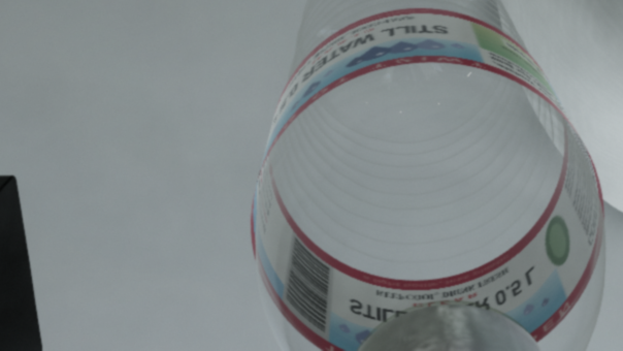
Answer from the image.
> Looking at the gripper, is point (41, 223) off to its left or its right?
Left
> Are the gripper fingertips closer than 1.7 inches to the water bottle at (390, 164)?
Yep
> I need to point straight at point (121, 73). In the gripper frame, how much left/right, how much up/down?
Left by 3.5 inches, down by 1.8 inches
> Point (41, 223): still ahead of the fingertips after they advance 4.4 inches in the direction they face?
Yep
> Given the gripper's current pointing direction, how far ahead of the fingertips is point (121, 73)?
7.5 inches
